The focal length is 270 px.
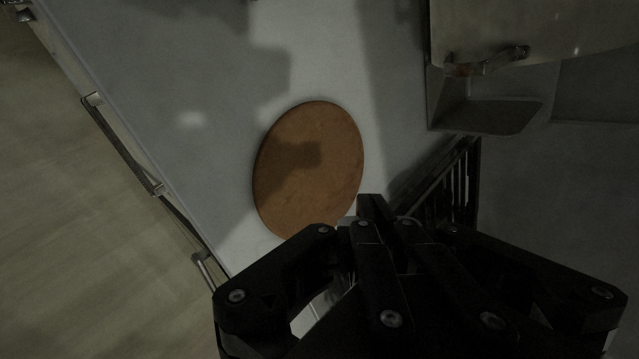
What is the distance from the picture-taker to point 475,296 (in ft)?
0.25

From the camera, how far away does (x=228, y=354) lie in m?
0.08

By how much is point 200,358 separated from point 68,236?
909 mm

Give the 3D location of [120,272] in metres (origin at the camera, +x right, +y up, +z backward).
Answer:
(-0.781, -0.367, -1.078)

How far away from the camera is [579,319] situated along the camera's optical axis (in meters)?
0.08

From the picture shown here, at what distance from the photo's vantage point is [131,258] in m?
1.09

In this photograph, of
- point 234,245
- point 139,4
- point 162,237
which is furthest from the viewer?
point 162,237

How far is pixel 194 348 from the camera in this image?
1381mm

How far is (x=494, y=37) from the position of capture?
31.5 centimetres

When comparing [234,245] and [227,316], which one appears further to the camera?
[234,245]

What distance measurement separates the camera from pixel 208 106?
0.822ft

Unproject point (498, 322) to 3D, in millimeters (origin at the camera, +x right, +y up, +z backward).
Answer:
(45, -36, -69)

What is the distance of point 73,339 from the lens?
1.02 m

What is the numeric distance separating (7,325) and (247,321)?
135.5 cm

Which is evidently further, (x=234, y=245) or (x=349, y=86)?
(x=349, y=86)

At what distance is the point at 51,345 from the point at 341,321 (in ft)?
4.70

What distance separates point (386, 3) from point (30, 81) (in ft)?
3.38
